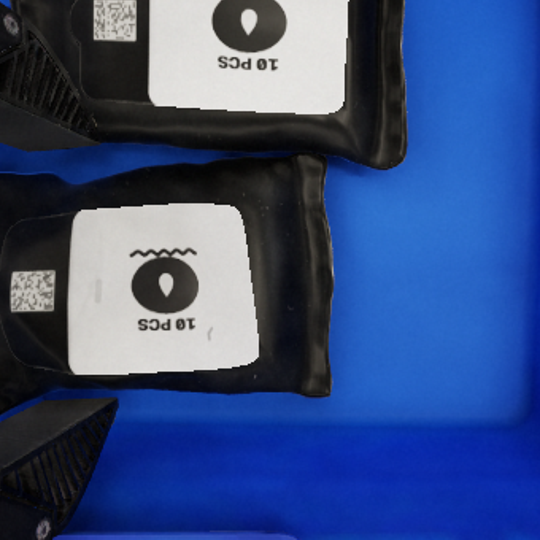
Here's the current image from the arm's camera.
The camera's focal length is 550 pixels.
> On which side, left or right, of the fingers is the point at (539,11)?
right
> After a 80 mm push forward along its pointing axis, is the end effector still shy of the point at (421,191)? True or false?
false
> Left or right of the gripper: the point at (421,191)?
right
> How much approach distance remains between the fingertips and the point at (539,11)?
about 43 mm
